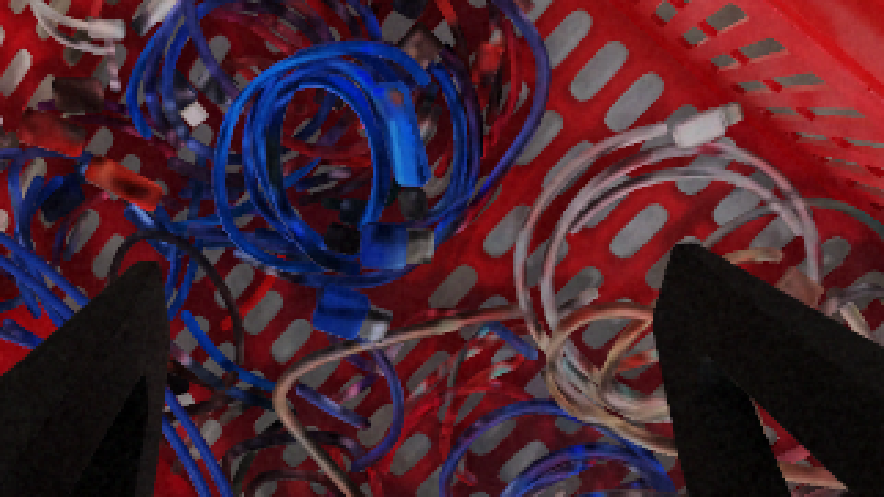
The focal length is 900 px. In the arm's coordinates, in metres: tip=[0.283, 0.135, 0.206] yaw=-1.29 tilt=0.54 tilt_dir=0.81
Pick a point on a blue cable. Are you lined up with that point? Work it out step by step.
Blue cable: pixel (402, 130)
Where the gripper would land: (532, 140)
Gap right in the picture ≈ -0.028 m
Gap up in the picture ≈ 0.009 m
Picture right, in the arm's axes = (cos(yaw), sin(yaw)) = (cos(-1.29), sin(-1.29)) = (0.277, -0.961)
Picture up, in the arm's axes = (-sin(yaw), cos(yaw)) = (0.961, 0.277)
Move = gap right × picture right + gap up × picture up = -0.028 × (0.277, -0.961) + 0.009 × (0.961, 0.277) = (0.001, 0.029) m
Goal = tip + move = (0.283, 0.135) + (0.001, 0.029) = (0.284, 0.164) m
Distance to move = √(0.001² + 0.029²) = 0.029 m
Lined up (within 0.02 m)? 0.029 ≥ 0.02, so no
